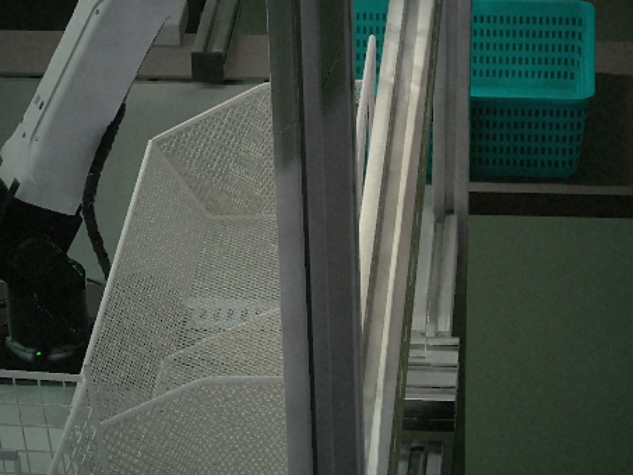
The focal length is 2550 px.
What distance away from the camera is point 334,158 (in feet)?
3.266

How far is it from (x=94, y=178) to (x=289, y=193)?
0.891m

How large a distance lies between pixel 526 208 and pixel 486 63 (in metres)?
0.203

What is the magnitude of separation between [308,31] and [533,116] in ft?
4.001

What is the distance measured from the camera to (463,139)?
7.024 ft

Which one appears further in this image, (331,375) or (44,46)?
(44,46)

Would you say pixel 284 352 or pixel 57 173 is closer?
pixel 284 352

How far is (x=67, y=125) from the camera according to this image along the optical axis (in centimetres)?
188.7

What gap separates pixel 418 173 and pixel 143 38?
507 mm

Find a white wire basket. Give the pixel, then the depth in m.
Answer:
(3, 456), 1.125 m

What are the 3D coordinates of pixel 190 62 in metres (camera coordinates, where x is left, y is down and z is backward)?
(0.120, -0.167, -2.433)

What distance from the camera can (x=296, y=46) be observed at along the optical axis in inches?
38.59

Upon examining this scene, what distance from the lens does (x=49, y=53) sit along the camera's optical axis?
245.5 centimetres

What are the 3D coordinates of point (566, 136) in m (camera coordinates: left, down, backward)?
(-0.215, -0.087, -2.192)

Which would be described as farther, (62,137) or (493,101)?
(493,101)

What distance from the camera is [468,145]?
7.107 feet

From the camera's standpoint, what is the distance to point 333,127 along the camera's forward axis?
98.8 centimetres

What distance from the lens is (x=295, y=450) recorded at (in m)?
1.071
